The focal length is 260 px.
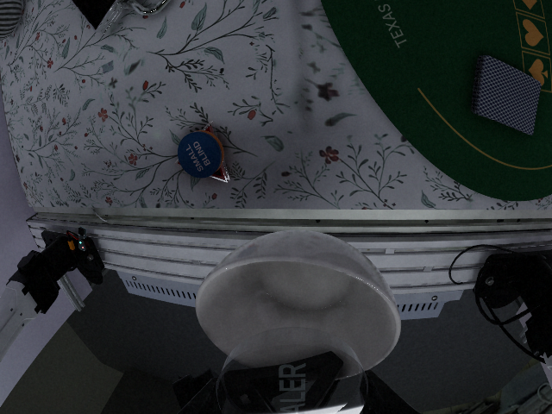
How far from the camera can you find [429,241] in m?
0.269

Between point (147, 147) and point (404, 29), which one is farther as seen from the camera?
point (147, 147)

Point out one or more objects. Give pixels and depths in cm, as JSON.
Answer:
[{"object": "blue small blind button", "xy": [201, 155], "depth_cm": 24.6}]

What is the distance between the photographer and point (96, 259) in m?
0.367

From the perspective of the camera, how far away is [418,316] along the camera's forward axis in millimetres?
331

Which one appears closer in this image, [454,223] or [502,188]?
[502,188]

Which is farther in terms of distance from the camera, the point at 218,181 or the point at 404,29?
the point at 218,181

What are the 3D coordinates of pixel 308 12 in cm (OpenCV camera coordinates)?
(3.0, -17.8, 18.5)

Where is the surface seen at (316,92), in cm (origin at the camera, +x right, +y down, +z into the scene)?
(3.8, -10.6, 22.0)

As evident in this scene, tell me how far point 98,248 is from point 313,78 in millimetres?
455

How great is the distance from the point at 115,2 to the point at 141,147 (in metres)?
0.180

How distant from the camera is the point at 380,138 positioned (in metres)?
0.227

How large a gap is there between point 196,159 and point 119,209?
0.668 feet

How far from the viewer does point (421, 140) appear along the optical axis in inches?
8.54

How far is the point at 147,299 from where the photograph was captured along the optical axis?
1.688 metres

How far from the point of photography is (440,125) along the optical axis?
0.206 metres

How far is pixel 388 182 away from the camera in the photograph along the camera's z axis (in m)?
0.245

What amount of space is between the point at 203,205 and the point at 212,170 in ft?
0.201
